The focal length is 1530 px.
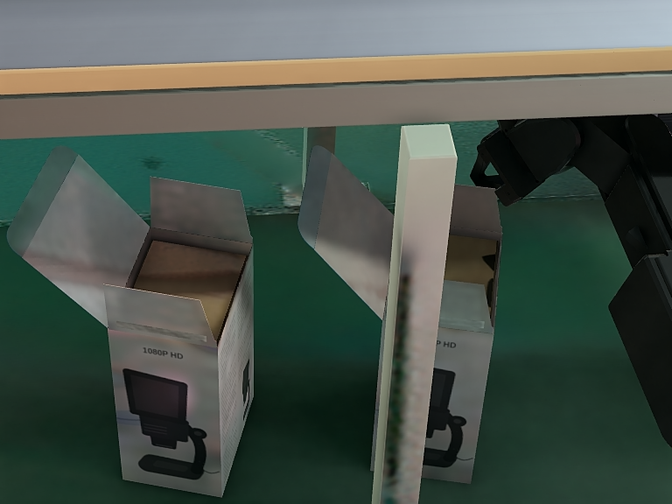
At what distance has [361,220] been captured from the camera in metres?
1.525

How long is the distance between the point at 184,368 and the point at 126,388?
76mm

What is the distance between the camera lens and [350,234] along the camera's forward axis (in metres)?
1.496

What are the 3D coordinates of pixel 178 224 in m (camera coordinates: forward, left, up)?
(1.553, 0.161, 0.028)

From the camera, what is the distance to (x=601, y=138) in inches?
54.15

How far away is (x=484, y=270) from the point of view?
154.1 centimetres

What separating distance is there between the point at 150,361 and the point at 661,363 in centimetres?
50.0

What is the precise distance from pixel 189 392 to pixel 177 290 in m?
0.102

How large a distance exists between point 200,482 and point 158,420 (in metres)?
0.099

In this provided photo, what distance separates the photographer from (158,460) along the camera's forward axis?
1.587m

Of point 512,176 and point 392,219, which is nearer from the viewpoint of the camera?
point 512,176

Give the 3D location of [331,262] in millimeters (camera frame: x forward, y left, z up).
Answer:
(1444, 5, -10)

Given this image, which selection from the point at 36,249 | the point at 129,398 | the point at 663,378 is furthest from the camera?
the point at 129,398

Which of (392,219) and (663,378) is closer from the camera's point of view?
(663,378)

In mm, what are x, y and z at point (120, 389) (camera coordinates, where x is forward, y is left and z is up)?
(1520, 215, -137)

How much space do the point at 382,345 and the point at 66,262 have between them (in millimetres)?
317

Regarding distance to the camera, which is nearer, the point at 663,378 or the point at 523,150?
the point at 663,378

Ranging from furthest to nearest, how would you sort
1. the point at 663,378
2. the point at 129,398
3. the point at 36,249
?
the point at 129,398 → the point at 36,249 → the point at 663,378

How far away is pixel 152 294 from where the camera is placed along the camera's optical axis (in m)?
1.407

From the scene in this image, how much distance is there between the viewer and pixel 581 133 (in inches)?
54.49

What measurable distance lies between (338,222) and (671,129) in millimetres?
641

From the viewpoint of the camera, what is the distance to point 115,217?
152.6cm

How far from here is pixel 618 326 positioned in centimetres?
132.1
